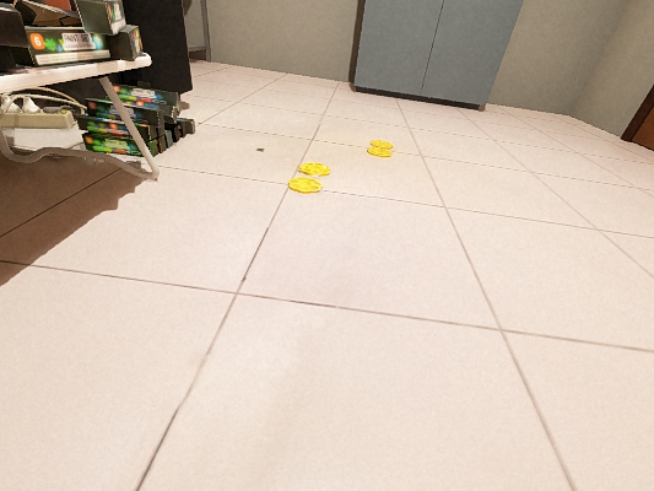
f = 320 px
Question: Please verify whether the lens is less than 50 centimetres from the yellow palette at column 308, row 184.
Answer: No

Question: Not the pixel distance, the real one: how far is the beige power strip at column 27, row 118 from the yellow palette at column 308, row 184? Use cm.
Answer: 83.9

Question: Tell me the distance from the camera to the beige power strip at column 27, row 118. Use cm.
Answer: 94.0

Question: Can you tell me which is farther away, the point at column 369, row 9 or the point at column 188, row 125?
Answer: point at column 369, row 9

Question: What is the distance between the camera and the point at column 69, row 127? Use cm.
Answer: 98.3

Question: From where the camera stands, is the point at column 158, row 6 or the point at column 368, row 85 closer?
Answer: point at column 158, row 6

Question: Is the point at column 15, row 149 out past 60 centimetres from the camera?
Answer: Yes

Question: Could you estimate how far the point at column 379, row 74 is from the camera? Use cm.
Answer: 203.4

